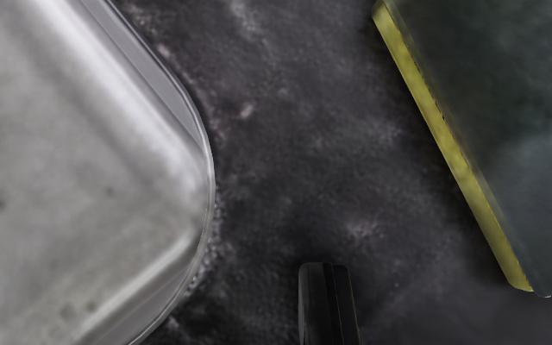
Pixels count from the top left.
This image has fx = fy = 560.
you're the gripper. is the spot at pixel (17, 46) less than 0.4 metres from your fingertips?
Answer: Yep.
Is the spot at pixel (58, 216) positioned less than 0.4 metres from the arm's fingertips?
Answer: Yep.
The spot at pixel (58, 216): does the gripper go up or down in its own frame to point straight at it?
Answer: Down.
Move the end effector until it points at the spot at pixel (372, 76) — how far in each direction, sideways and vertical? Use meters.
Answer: Right by 0.01 metres; up by 0.05 metres.
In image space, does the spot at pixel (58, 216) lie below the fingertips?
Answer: Nope.
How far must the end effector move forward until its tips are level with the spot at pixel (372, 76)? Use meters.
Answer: 0.04 metres.
